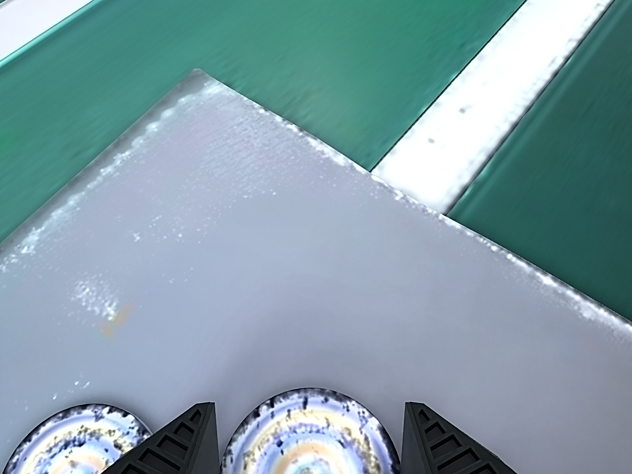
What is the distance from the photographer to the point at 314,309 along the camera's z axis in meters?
0.169

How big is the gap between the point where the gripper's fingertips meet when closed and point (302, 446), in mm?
4

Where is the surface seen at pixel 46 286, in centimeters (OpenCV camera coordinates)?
(-9.8, 1.8, 17.1)

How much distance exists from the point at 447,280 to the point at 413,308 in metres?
0.017

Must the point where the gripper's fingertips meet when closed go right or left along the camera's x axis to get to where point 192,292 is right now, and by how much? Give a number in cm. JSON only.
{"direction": "left", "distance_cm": 4.3}

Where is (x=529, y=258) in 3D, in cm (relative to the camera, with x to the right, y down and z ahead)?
(8.7, 0.9, 19.2)

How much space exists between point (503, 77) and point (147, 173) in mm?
177

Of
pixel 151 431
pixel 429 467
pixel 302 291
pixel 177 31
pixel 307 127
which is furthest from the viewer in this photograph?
pixel 177 31

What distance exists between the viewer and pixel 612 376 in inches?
6.26

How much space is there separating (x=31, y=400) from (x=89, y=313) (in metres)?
0.032

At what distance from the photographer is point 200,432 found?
103 millimetres

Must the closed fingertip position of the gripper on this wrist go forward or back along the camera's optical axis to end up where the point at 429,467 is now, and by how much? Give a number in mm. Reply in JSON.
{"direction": "back", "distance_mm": 25}

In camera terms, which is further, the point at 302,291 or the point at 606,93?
the point at 606,93

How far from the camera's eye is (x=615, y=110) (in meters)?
0.228

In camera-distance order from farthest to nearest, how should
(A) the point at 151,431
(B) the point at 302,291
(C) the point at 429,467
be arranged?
(B) the point at 302,291
(A) the point at 151,431
(C) the point at 429,467

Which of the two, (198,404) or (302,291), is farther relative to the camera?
(302,291)

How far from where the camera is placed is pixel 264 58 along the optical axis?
9.49 inches

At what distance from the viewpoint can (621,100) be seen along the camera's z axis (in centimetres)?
23.1

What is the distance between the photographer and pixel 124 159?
19.4cm

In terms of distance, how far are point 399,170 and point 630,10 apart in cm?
17.4

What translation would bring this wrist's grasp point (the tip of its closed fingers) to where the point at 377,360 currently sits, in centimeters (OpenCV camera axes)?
(2.3, -1.0, 4.3)

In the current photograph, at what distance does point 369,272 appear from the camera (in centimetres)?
17.5

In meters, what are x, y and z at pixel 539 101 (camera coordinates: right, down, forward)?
(0.110, -0.066, 0.230)

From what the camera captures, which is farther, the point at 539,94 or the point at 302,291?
the point at 539,94

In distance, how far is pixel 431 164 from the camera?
21.2cm

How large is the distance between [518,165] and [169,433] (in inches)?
7.17

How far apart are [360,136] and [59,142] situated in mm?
139
